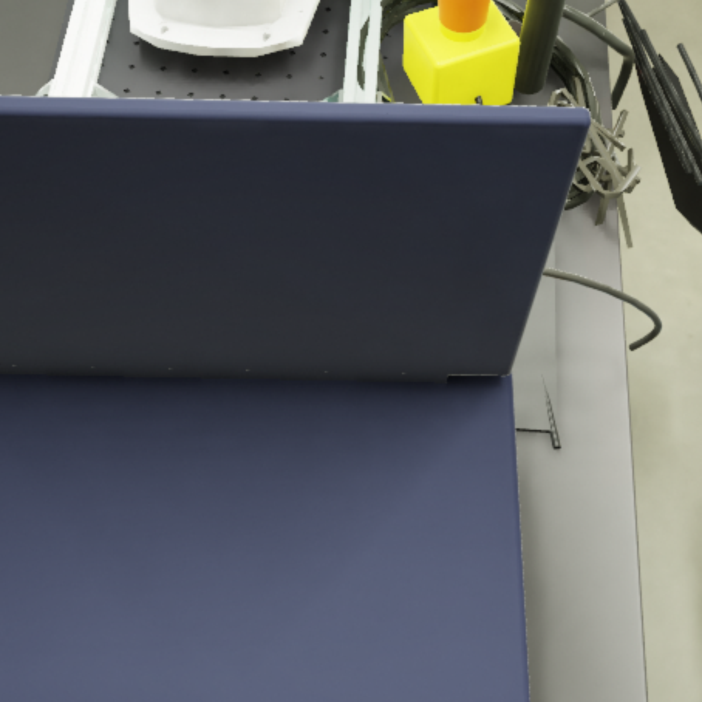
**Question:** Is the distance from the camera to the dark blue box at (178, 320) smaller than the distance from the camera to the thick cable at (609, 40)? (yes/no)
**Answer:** Yes

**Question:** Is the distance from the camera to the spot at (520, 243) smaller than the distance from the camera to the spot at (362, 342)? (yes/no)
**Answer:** Yes

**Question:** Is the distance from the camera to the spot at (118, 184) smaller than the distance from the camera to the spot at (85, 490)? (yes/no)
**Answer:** Yes

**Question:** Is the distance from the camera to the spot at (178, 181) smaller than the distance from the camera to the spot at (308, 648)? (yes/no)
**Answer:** Yes

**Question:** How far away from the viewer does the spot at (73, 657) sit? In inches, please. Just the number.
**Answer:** 21.5

